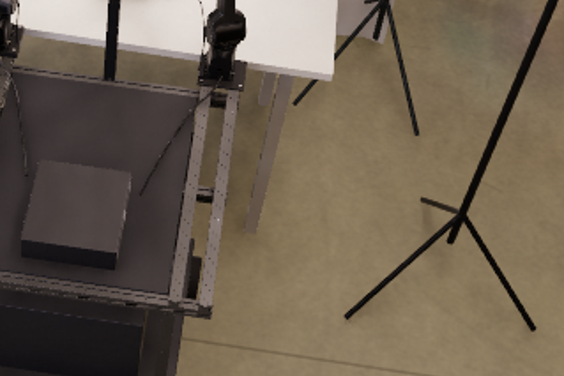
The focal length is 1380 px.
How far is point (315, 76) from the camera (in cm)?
371.7
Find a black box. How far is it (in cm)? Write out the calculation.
Pixel: (91, 207)
Edge pixels: (28, 207), (123, 221)
Apparent size = sqrt((123 - 28)^2 + (221 - 207)^2) = 96 px
Actual size ≈ 23.2 cm
Depth = focal length * actual size / apparent size = 1380 * 23.2 / 96 = 333.5 cm
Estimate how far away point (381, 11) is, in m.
4.593
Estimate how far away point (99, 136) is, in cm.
354.9
